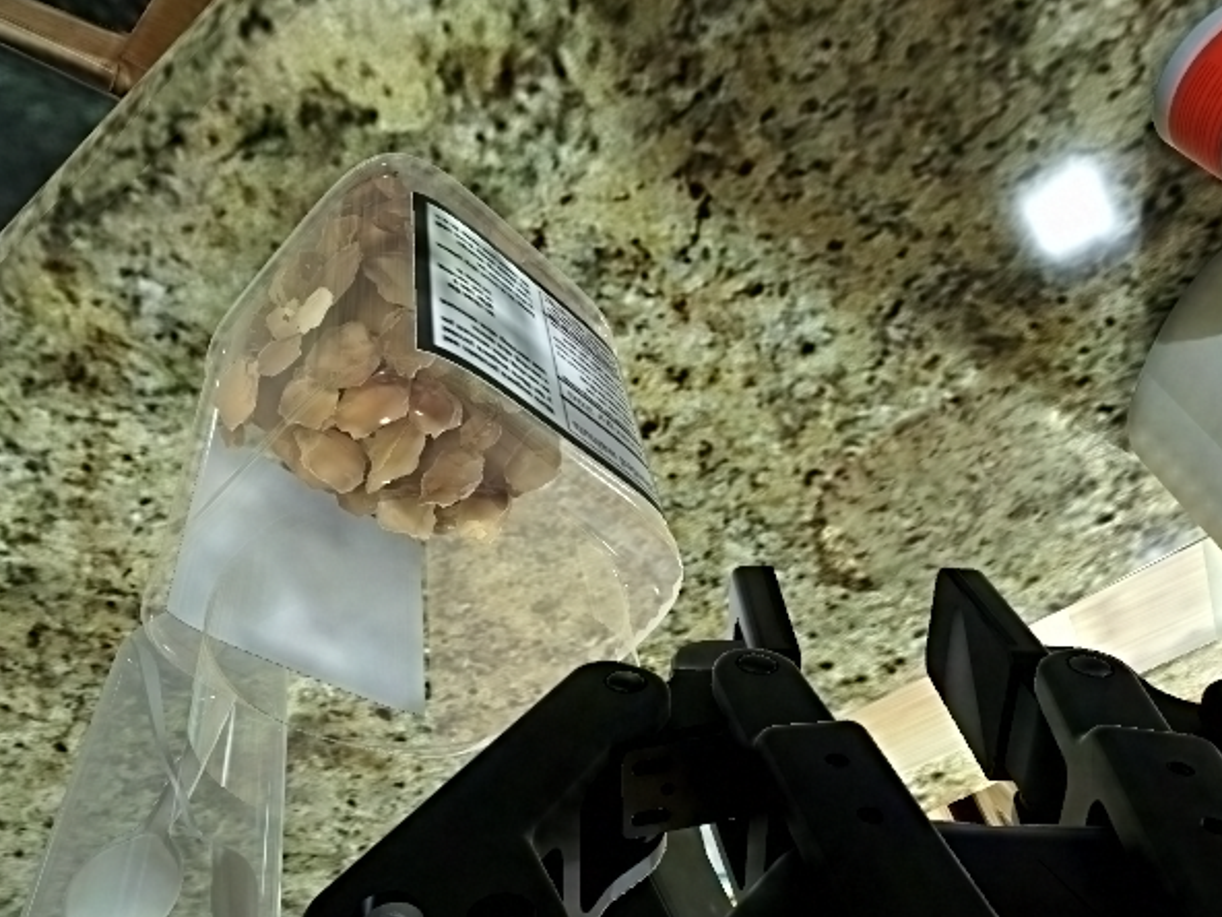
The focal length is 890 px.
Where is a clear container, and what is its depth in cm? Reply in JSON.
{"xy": [335, 511], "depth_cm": 19.1}
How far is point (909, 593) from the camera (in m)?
0.492
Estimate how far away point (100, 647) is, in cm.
42.2
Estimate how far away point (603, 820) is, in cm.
11.9
